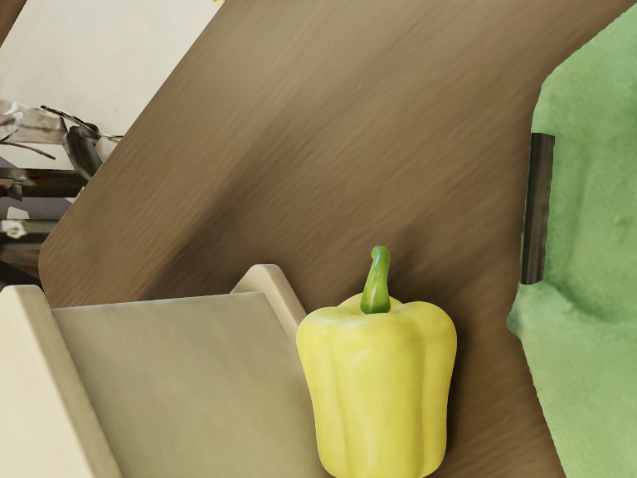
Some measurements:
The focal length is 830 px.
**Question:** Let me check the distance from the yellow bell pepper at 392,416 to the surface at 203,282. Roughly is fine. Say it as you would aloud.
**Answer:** fourteen centimetres

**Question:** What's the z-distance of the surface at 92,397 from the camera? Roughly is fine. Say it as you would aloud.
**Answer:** twenty-four centimetres

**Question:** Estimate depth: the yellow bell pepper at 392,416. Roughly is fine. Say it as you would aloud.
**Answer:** twenty-five centimetres

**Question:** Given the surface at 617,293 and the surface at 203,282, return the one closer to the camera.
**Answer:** the surface at 617,293

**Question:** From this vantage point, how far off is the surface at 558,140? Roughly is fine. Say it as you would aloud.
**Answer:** twenty-four centimetres

